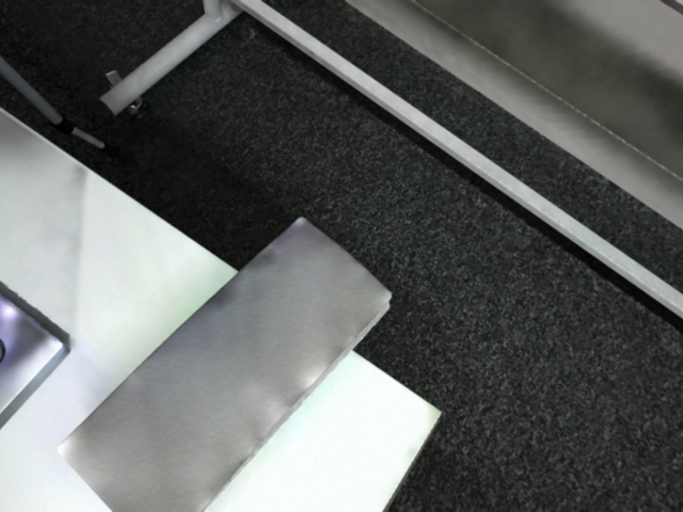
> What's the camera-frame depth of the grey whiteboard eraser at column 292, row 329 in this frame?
24.5 cm
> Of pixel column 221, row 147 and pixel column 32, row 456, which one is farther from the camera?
pixel column 221, row 147
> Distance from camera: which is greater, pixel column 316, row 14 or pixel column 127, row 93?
pixel column 316, row 14
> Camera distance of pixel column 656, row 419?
102.9 cm
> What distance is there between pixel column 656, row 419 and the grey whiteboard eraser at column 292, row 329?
100.1 cm
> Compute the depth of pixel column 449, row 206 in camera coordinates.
113.8 cm
